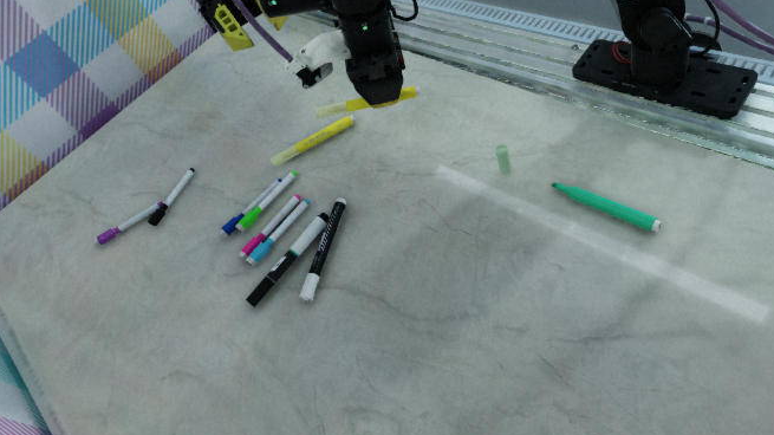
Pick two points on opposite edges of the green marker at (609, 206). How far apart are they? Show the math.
Physical size ≈ 12.3 cm
Endpoints: (551, 183), (660, 227)
Apparent size = √((660 - 551)² + (227 - 183)²) = 118 px
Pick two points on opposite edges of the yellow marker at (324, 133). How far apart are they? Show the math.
Physical size ≈ 9.8 cm
Endpoints: (296, 149), (354, 117)
Apparent size = √((354 - 296)² + (149 - 117)²) = 66 px
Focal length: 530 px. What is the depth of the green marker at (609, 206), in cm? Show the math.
Depth = focal length · physical size / apparent size = 530 · 12.3 / 118 = 55.2 cm
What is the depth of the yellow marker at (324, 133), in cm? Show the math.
Depth = focal length · physical size / apparent size = 530 · 9.8 / 66 = 78.7 cm
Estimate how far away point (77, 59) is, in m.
1.016
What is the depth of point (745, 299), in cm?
48.8
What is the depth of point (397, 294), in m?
0.599
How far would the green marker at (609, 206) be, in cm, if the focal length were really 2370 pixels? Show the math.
Depth = focal length · physical size / apparent size = 2370 · 12.3 / 118 = 247.0 cm
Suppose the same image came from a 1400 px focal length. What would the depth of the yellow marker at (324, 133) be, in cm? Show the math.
Depth = focal length · physical size / apparent size = 1400 · 9.8 / 66 = 207.9 cm
